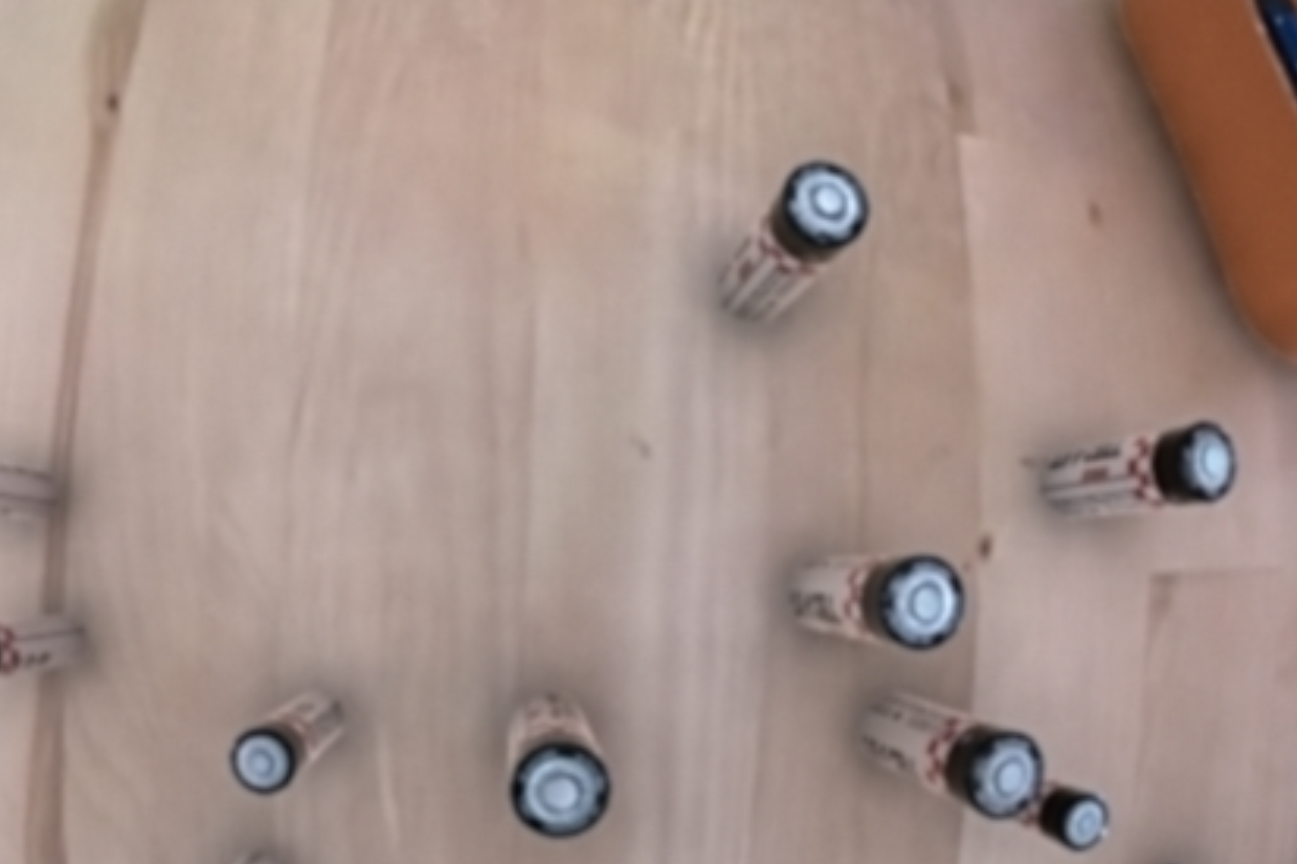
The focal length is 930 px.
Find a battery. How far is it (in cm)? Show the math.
Position in the image: (563, 761)
Edges: (509, 765), (605, 765)
Span in the image = 605 - 509 = 96 px
Actual span: about 1.3 cm
Depth = focal length * actual span / span in the image = 930 * 1.3 / 96 = 12.6 cm
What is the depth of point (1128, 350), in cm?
17.9
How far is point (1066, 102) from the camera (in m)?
0.187
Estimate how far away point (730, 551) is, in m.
0.174
